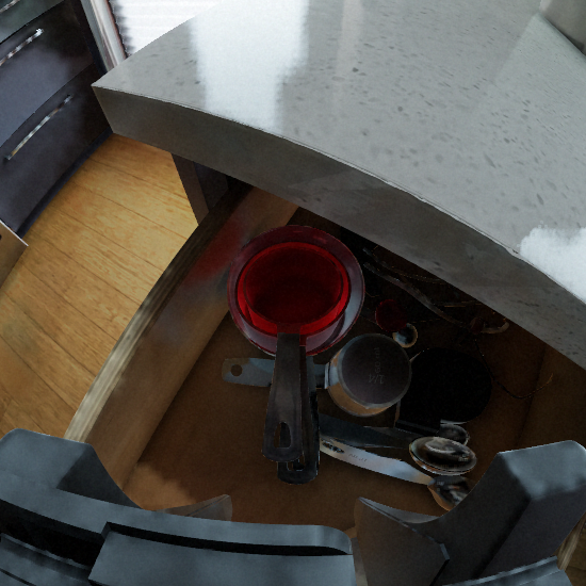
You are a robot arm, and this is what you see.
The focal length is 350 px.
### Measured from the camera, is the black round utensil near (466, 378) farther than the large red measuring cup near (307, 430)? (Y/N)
Y

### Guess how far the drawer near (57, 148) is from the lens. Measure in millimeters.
about 1070 millimeters

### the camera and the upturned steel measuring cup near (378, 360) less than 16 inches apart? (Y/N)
Y

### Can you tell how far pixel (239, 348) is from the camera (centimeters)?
about 24.1 centimeters

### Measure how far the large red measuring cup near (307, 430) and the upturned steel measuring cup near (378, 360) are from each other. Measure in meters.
about 0.063 meters

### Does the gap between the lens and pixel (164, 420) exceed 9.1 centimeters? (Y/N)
Y

